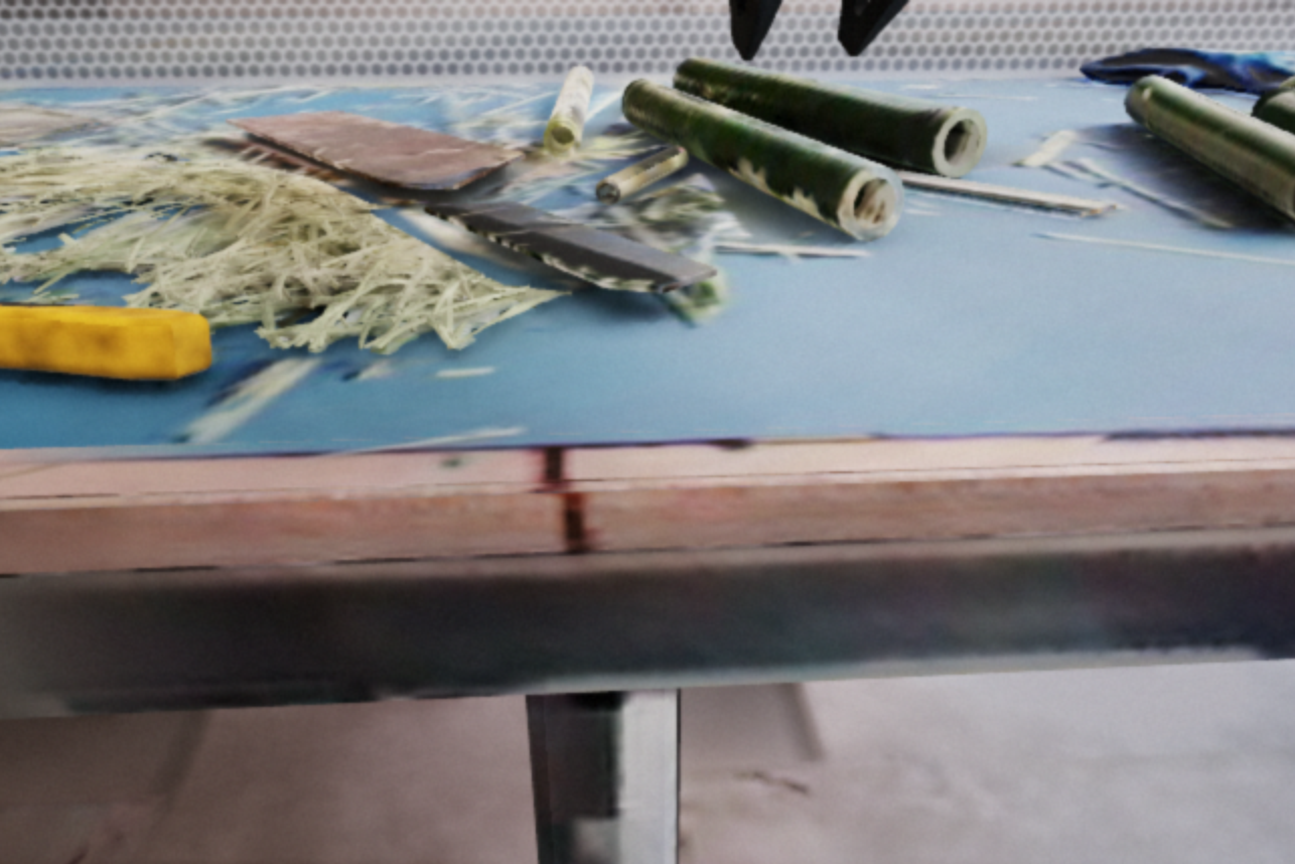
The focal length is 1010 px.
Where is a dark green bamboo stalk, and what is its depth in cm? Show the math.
Position in the image: (748, 150)
Endpoints: (747, 183), (775, 126)
Apparent span = sqrt((775 - 747)^2 + (183 - 126)^2) = 64 px
Actual span: about 2.6 cm
Distance from the camera = focal length * actual span / apparent span = 1010 * 2.6 / 64 = 41.0 cm
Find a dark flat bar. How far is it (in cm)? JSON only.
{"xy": [617, 260], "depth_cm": 30.2}
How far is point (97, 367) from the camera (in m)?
0.244
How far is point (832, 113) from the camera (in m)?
0.493
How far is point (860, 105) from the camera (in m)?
0.478
